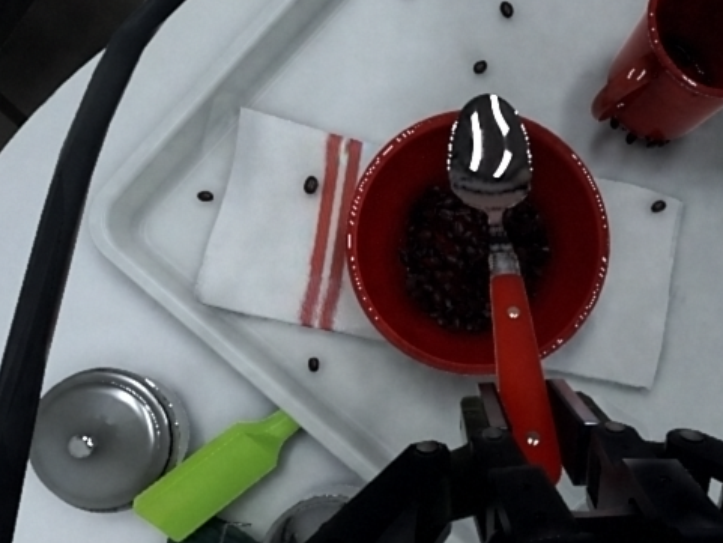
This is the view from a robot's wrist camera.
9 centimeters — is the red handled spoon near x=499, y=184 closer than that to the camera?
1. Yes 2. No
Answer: 2. No
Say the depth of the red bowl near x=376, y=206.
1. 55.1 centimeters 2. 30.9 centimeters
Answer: 2. 30.9 centimeters
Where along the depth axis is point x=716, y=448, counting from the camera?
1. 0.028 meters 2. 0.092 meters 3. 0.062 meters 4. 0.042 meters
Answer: 2. 0.092 meters
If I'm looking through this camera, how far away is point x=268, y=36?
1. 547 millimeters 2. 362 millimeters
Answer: 2. 362 millimeters
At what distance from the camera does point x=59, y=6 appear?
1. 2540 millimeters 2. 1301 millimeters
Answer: 2. 1301 millimeters
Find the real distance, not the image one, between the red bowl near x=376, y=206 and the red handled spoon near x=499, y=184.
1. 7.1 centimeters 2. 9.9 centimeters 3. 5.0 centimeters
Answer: 2. 9.9 centimeters
